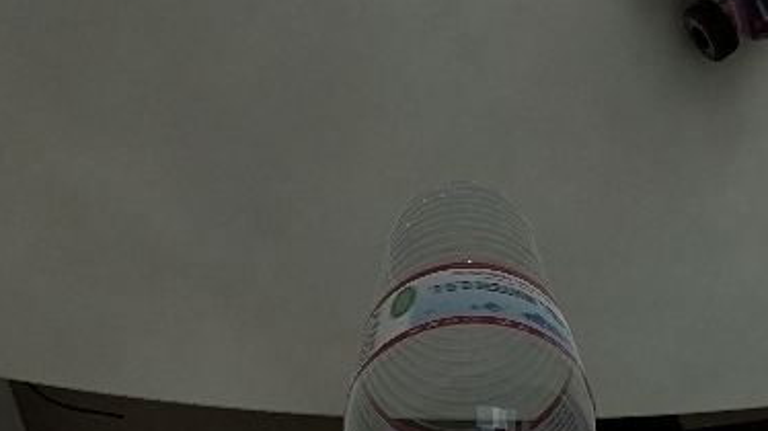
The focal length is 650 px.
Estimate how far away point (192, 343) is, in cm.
32.2
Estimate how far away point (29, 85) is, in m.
0.271
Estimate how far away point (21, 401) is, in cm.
124.2
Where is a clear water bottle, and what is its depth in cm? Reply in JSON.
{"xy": [465, 413], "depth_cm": 12.3}
